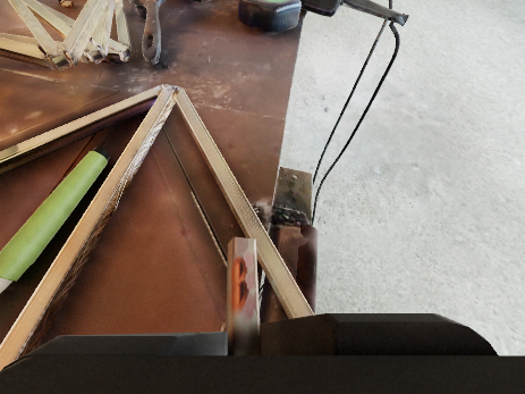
Depth aside, aligning with the green marker at [50, 216] needs a move of 126 mm to the left and 57 mm up.
The axial distance from the jaws to the green marker at [50, 216] is 47 mm.
